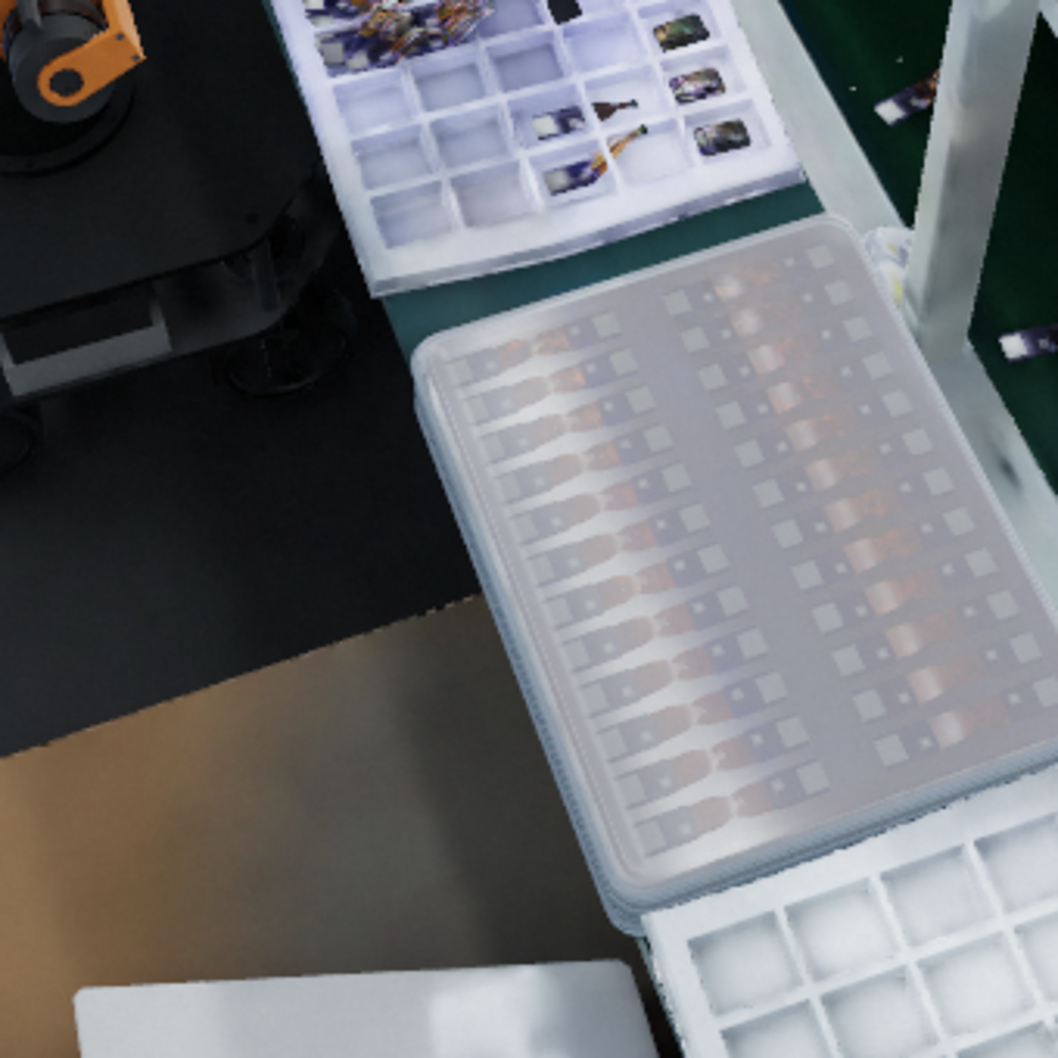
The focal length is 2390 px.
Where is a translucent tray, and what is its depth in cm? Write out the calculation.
Location: (701, 664)
Endpoints: (516, 628), (973, 452)
Span in pixels = √((973 − 516)² + (628 − 452)²) = 490 px
Physical span ≈ 31.6 cm
Distance = focal length × physical span ÷ span in pixels = 2390 × 31.6 ÷ 490 = 154.1 cm
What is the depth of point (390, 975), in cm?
157.9
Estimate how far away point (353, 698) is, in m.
1.773
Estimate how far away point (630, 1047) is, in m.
1.549
